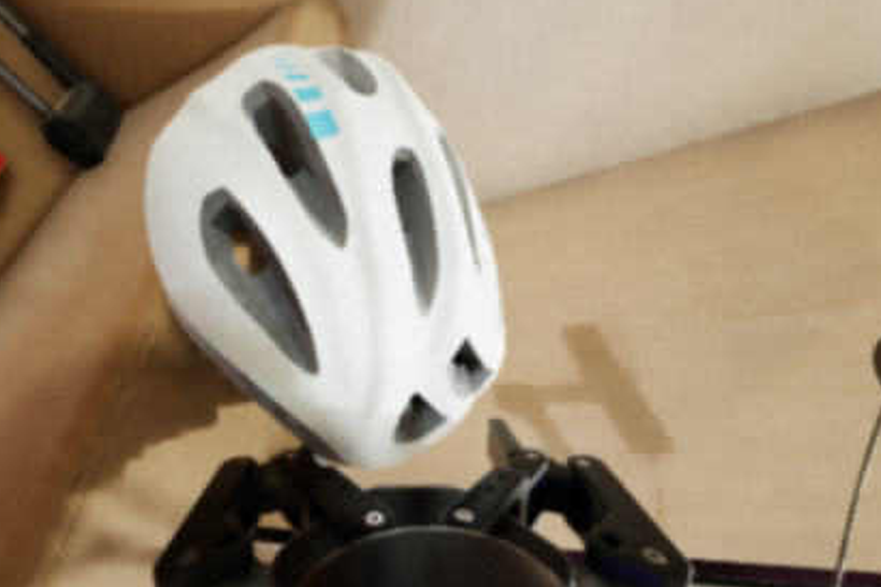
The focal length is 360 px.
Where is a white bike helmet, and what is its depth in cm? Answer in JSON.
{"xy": [342, 183], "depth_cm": 11.7}
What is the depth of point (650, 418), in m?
0.521
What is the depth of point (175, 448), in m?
0.181
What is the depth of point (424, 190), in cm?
13.6
